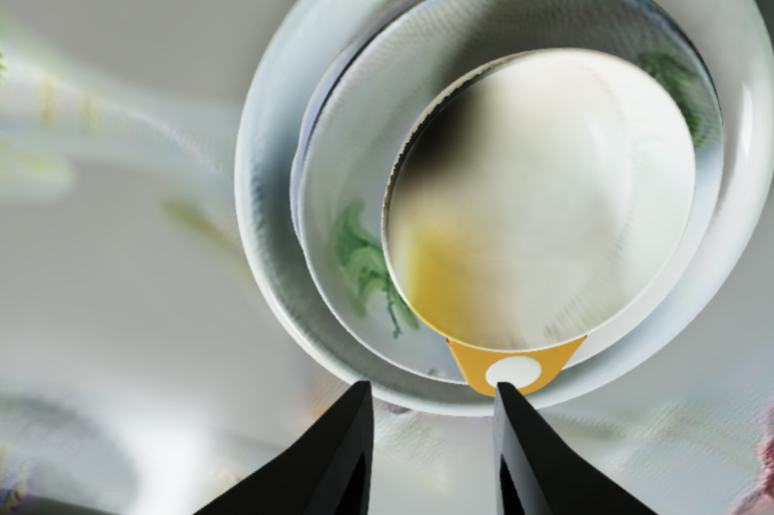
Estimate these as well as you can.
how much distance between gripper fingers and the cream bowl @ (x=491, y=247)
Answer in centimeters. Answer in JSON.
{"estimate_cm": 13.3}

Does the spot at (x=401, y=389) appear on the left or right relative to the tool tip? Answer in JSON.
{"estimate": "left"}

From the tips of the fingers, how far is it to the spot at (x=417, y=59), in centimeters? Answer in JSON.
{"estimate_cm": 12.4}

How far off are the gripper fingertips from the spot at (x=649, y=279), in centimeters? Answer in JSON.
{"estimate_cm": 12.6}

How far back from the lens is the spot at (x=401, y=389), in centimeters? Answer in JSON.
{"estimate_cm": 26.1}

